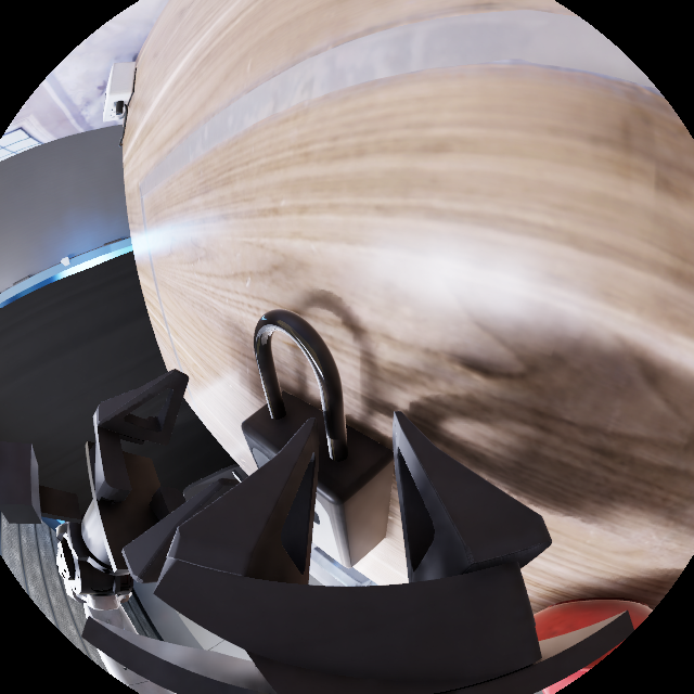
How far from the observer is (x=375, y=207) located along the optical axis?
87 millimetres

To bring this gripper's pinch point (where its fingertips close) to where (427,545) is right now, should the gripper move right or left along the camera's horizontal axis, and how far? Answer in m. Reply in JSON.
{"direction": "right", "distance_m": 0.025}

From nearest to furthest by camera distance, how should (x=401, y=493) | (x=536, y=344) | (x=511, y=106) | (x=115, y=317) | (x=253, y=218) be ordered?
(x=511, y=106) < (x=536, y=344) < (x=401, y=493) < (x=253, y=218) < (x=115, y=317)

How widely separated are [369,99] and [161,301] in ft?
1.446

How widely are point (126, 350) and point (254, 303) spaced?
1822 millimetres

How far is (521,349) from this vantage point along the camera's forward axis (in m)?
0.074

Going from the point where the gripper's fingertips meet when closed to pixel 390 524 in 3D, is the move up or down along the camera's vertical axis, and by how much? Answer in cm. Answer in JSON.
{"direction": "down", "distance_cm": 9.4}

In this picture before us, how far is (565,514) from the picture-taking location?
7.7 centimetres

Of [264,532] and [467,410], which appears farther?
[467,410]

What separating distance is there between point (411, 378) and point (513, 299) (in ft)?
0.169

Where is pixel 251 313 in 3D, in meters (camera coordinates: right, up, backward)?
(-0.063, 0.022, -0.175)

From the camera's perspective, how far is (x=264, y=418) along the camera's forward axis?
15.8 centimetres

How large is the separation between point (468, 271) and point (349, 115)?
7.0 cm

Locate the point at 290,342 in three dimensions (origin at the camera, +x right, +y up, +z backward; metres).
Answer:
(-0.032, 0.003, -0.156)

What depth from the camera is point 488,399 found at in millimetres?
88

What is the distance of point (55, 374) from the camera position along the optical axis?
100.7cm

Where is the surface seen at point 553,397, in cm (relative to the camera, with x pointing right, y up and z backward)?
(6.5, -1.6, -7.0)

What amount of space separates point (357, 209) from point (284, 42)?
0.323 feet

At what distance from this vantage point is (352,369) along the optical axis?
0.129m

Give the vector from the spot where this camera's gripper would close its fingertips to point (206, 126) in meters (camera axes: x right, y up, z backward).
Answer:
(-0.099, 0.183, -0.015)

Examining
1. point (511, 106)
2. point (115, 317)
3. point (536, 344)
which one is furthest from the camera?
point (115, 317)

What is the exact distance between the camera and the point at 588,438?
0.212 feet

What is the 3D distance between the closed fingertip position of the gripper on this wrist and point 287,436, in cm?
4.7

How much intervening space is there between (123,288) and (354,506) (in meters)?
1.813

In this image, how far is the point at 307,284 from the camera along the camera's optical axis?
0.414 ft

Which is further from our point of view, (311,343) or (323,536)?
(323,536)

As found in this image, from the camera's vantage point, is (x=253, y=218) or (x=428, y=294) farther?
(x=253, y=218)
